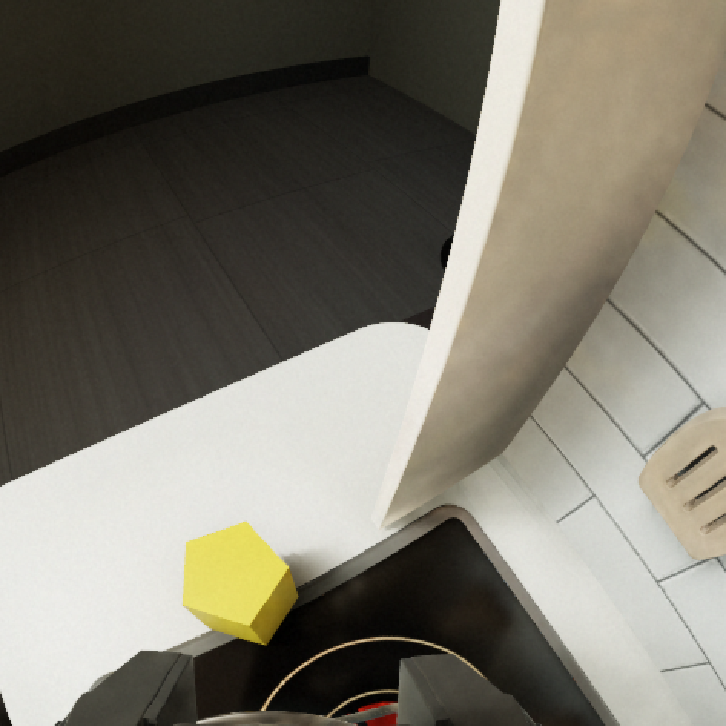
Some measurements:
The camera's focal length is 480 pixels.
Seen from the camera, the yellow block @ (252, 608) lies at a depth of 142 mm.
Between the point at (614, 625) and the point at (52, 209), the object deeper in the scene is the point at (52, 209).
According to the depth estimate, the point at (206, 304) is 1024 mm from the camera.
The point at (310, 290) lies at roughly 1077 mm from the camera.
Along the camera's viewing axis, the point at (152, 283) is 1054 mm out.
